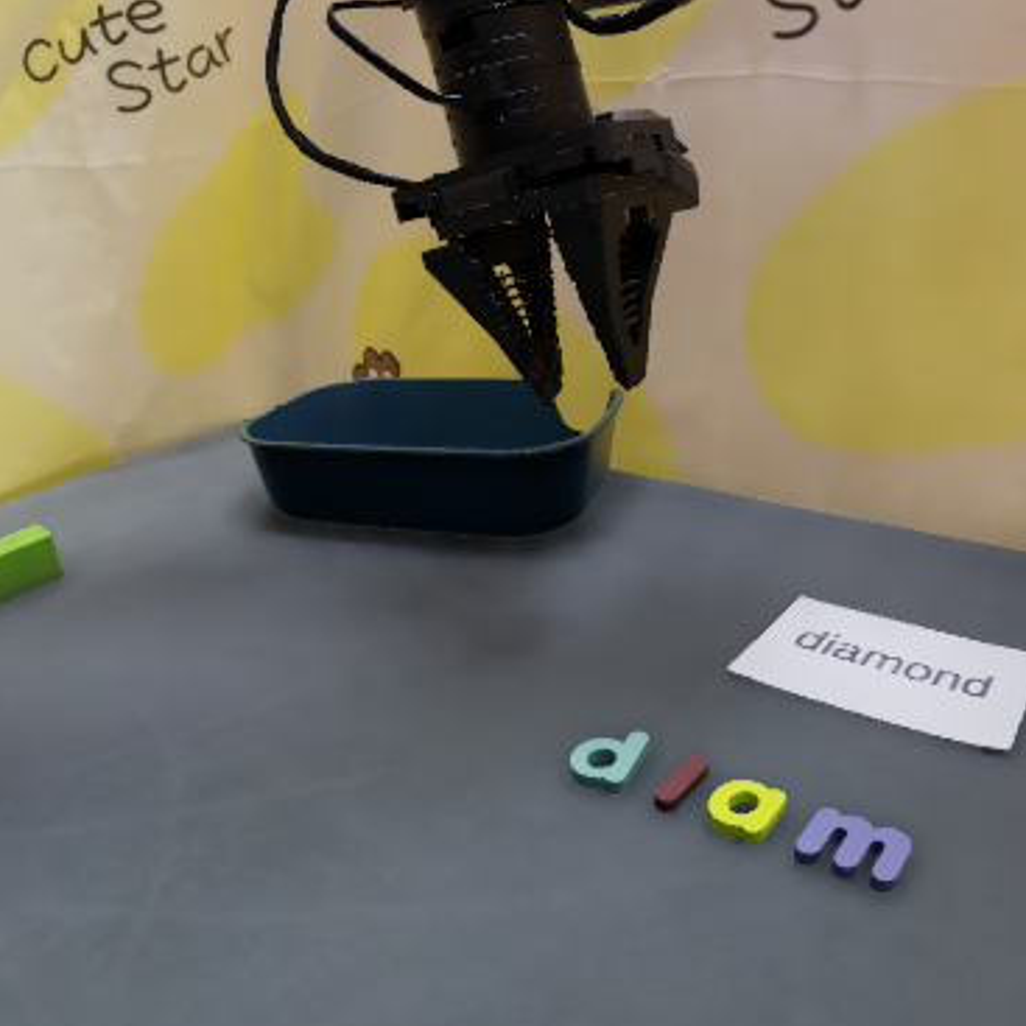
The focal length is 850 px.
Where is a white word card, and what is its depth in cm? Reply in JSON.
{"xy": [842, 641], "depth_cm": 37.9}
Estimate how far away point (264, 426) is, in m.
0.589
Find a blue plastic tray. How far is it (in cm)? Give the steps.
Location: (373, 473)
Endpoints: (240, 440), (608, 464)
Apparent span = √((608 − 240)² + (464 − 440)²) = 369 px
True span ≈ 24.1 cm
Distance from the camera = focal length × true span / apparent span = 850 × 24.1 / 369 = 55.5 cm
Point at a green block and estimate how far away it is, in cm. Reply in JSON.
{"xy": [34, 552], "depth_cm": 47.1}
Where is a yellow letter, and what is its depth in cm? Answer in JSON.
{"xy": [725, 798], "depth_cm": 28.0}
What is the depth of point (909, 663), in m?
0.355
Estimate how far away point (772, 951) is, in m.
0.219
